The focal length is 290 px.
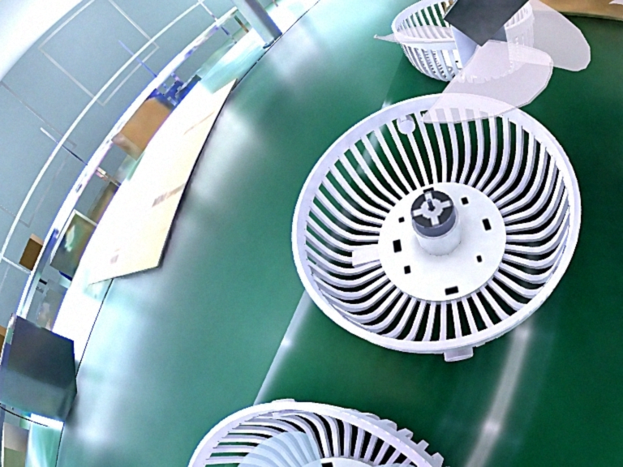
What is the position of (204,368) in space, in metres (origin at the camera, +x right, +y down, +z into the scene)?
(-0.099, 0.125, 0.234)

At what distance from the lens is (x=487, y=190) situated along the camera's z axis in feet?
0.561

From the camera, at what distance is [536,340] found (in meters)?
0.117

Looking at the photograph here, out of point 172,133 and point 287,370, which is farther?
point 172,133

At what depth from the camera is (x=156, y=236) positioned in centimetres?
40.9

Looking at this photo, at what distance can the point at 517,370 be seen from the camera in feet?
0.378

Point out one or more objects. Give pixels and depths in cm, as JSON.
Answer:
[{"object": "white fan blade", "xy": [498, 75], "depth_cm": 9.0}, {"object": "beige sheet", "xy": [126, 255], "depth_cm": 45.1}, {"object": "white fan housing", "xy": [449, 264], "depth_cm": 16.1}]

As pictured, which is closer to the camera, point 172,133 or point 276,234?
point 276,234

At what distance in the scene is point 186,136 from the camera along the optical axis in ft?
1.935

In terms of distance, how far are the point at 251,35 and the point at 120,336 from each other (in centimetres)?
114.9

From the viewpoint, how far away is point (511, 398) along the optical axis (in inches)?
4.32

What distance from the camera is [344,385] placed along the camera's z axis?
16.5cm

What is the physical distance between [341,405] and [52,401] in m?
0.579

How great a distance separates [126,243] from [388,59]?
554mm

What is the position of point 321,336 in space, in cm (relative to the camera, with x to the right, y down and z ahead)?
(0.7, 7.1, 19.2)

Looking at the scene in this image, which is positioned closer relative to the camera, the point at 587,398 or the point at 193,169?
the point at 587,398

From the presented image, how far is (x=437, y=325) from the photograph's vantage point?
0.507 feet

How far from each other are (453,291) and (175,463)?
0.286 metres
